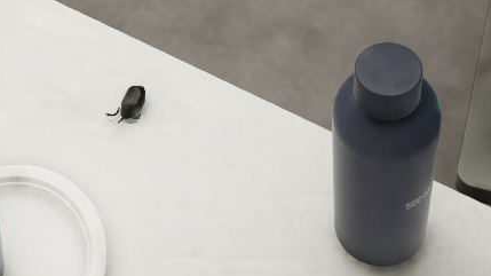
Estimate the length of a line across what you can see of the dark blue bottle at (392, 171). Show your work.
True size ≈ 6.9 cm
Opposite edges: (333, 167), (433, 174)
Size in the image = sqrt((433 - 333)^2 + (174 - 167)^2) = 100 px
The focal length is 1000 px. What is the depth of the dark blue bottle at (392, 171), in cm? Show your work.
Distance from the camera = focal length * true size / size in the image = 1000 * 6.9 / 100 = 69.0 cm
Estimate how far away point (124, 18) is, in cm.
210.4
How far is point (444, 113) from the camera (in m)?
1.85
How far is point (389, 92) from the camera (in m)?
0.62
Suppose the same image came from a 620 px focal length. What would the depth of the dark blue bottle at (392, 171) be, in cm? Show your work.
Distance from the camera = focal length * true size / size in the image = 620 * 6.9 / 100 = 42.8 cm
